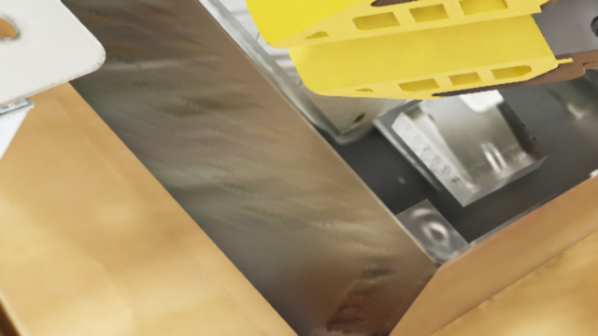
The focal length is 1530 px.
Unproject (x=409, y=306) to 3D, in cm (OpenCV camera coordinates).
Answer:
(3.0, 3.7, 41.1)

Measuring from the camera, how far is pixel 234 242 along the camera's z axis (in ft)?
1.478

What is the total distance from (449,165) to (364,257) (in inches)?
3.60

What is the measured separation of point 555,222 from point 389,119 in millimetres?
79

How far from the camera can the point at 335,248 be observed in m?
0.421

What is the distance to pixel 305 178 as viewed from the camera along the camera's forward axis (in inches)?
16.55

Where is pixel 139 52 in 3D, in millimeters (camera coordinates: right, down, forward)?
(-47, -34, 452)

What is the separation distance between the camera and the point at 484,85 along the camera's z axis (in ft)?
1.278

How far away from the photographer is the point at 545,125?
0.546 m

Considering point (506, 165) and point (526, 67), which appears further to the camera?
point (506, 165)

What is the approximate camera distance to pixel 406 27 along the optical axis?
1.103ft

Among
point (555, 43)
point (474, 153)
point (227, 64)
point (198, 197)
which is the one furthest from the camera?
point (474, 153)

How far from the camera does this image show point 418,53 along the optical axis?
0.376 metres

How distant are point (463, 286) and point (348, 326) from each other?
0.037 m

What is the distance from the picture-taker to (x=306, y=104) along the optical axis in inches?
19.86

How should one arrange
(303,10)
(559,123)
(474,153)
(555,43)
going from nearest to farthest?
(303,10)
(555,43)
(474,153)
(559,123)

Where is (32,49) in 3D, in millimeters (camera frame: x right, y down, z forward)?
(-62, -27, 354)

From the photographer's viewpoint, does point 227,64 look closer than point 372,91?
No

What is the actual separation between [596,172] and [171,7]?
133mm

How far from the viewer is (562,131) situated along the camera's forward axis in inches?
21.57

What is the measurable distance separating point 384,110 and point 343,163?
103 millimetres
